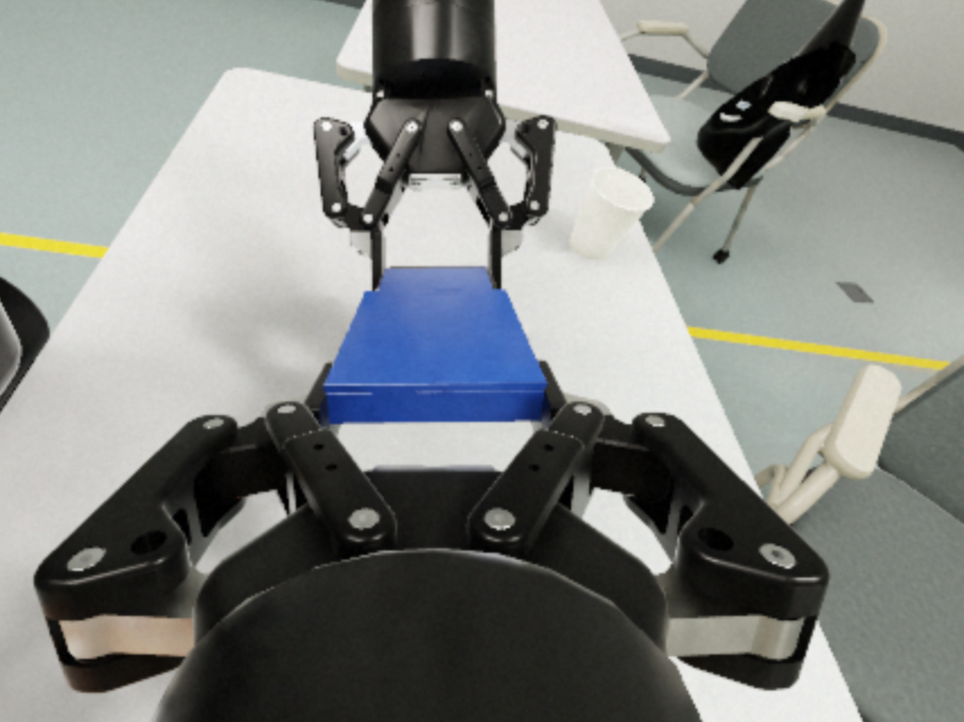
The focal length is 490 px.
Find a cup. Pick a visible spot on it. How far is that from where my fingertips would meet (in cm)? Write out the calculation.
Where the fingertips would meet: pixel (436, 376), depth ≈ 19.4 cm
Cup: pixel (603, 224), depth ≈ 55.5 cm
Forward = object depth − fingertip depth = 55.5 − 19.4 = 36.1 cm
Right of the fingertips ≈ 18.5 cm
Down from the fingertips ≈ -12.9 cm
Straight-line distance = √(forward² + right² + down²) = √(36.1² + 18.5² + (-12.9)²) = 42.6 cm
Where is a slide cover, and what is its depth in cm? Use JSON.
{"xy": [400, 326], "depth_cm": 20.3}
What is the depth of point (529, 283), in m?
0.551
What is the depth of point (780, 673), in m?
0.090
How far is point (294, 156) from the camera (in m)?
0.616
